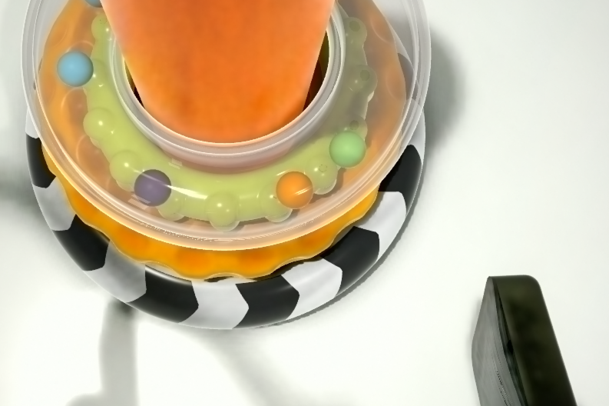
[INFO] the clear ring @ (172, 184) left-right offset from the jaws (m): 0.007 to the left
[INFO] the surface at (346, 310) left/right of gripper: right
